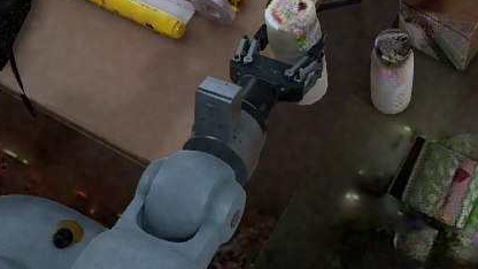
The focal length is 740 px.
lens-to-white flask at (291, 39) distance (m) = 0.87
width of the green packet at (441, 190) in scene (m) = 0.13
